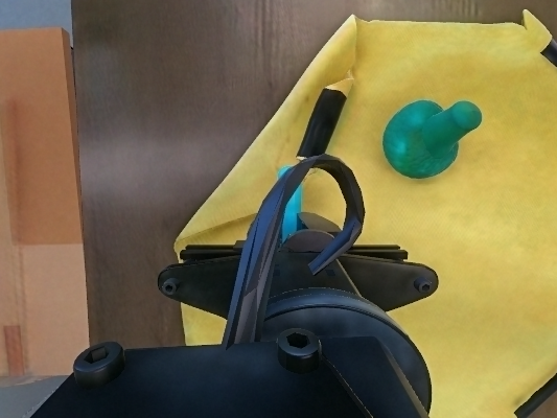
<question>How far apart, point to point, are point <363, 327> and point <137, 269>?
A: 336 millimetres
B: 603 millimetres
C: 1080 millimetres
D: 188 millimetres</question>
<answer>D</answer>
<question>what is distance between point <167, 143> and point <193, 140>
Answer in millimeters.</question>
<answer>20 millimetres.</answer>
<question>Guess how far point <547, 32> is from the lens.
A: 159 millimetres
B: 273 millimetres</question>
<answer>A</answer>
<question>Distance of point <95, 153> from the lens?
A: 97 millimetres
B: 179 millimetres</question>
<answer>B</answer>
